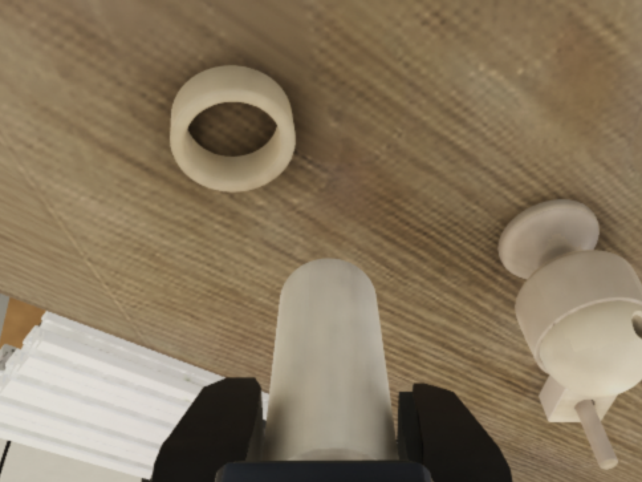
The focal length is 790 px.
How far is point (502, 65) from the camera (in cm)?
27.2
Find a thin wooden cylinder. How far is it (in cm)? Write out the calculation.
Location: (608, 460)
Opposite edges: (581, 401), (611, 468)
Span in pixels = √((611 − 581)² + (468 − 401)²) = 73 px
Physical span ≈ 3.6 cm
Distance = focal length × physical span ÷ span in pixels = 790 × 3.6 ÷ 73 = 39.0 cm
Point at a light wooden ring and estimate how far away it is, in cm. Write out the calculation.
Location: (216, 167)
Opposite edges: (232, 65), (232, 192)
Span in pixels = 192 − 65 = 127 px
Physical span ≈ 4.4 cm
Distance = focal length × physical span ÷ span in pixels = 790 × 4.4 ÷ 127 = 27.4 cm
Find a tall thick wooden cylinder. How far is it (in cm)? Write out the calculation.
Location: (334, 344)
Opposite edges: (273, 359), (384, 359)
Span in pixels = 384 − 273 = 111 px
Physical span ≈ 2.8 cm
Distance = focal length × physical span ÷ span in pixels = 790 × 2.8 ÷ 111 = 19.9 cm
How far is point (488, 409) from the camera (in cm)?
41.8
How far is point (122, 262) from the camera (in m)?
0.313
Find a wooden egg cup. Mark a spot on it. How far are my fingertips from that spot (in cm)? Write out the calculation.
Where the fingertips would meet: at (330, 418), depth ≈ 17.7 cm
Wooden egg cup: at (540, 231), depth ≈ 31.9 cm
Forward = object depth − fingertip depth = 31.9 − 17.7 = 14.2 cm
Right of the fingertips ≈ 8.4 cm
Down from the fingertips ≈ -4.8 cm
Distance = √(forward² + right² + down²) = √(14.2² + 8.4² + (-4.8)²) = 17.2 cm
